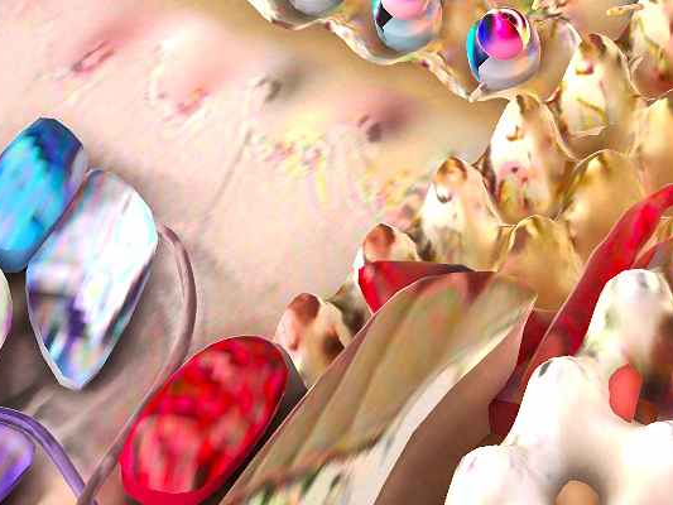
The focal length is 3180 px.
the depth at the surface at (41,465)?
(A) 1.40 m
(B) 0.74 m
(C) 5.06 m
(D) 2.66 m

A

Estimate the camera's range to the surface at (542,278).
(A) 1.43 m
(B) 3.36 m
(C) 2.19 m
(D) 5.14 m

A

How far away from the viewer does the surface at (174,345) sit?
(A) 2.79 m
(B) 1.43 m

B

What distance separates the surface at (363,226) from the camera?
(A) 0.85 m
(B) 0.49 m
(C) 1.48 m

C

